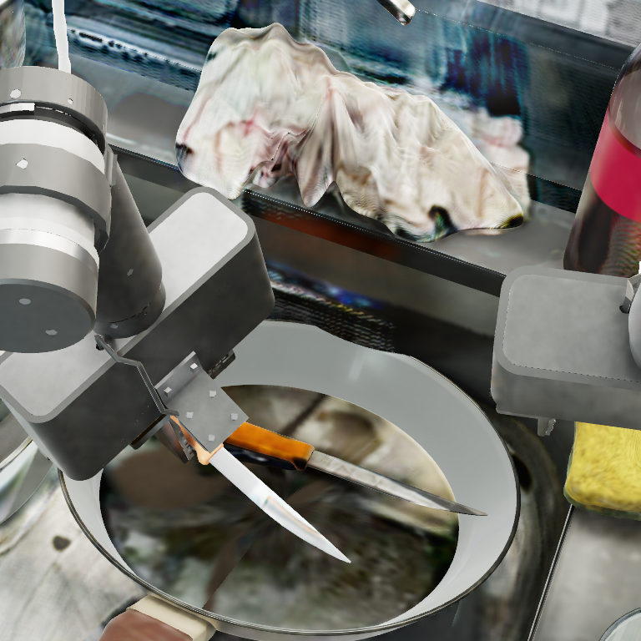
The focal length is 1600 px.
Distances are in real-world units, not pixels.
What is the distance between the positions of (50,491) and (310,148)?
276 mm

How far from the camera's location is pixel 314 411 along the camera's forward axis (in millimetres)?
1035

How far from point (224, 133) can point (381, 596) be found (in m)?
0.284

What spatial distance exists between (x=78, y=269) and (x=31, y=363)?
17.7 cm

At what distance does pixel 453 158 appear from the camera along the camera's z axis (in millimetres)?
914

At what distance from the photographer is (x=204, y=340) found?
0.809 metres

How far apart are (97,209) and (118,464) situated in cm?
37.3

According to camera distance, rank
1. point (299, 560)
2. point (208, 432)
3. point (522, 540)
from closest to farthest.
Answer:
point (208, 432) → point (299, 560) → point (522, 540)

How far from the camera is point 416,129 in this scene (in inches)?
36.59

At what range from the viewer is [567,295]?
2.104 ft

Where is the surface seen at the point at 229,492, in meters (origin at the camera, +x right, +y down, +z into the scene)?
(-0.055, 0.103, 0.960)

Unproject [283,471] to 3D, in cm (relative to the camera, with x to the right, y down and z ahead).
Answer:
(-2.3, 9.3, 98.3)

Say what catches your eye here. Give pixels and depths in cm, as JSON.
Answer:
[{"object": "dark handled utensil", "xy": [240, 456], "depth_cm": 98.7}, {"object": "dish cloth", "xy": [310, 111], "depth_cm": 92.9}, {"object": "knife", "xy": [267, 494], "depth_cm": 87.4}]

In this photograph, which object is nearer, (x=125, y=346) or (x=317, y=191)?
(x=125, y=346)

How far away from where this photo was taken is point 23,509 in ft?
3.284

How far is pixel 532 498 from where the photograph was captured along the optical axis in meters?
1.017

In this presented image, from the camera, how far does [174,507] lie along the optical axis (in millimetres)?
942

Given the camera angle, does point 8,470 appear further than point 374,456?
No
